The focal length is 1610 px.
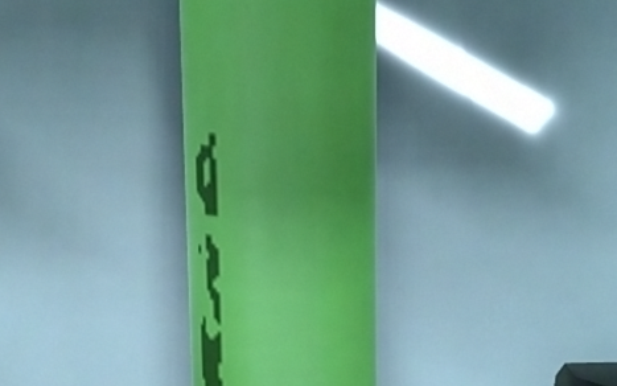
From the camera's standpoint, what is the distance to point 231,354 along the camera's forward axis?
0.406 ft

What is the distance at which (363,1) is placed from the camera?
121mm

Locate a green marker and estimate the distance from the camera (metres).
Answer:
(313,255), 0.122 metres

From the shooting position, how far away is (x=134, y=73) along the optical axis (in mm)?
142

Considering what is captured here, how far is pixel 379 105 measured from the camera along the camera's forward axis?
144mm

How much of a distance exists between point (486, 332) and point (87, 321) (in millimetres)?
38

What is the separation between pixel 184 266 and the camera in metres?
0.15

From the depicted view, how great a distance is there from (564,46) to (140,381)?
50 mm

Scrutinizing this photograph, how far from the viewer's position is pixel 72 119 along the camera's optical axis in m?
0.14

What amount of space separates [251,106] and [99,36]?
1.02 inches

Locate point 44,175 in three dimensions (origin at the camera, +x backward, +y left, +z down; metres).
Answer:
(-0.144, 0.024, -0.002)

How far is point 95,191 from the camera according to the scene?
14.5cm

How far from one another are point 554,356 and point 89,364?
0.04 m

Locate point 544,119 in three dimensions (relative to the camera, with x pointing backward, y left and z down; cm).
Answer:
(-14.5, -2.1, -0.7)

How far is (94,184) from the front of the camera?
0.14 metres
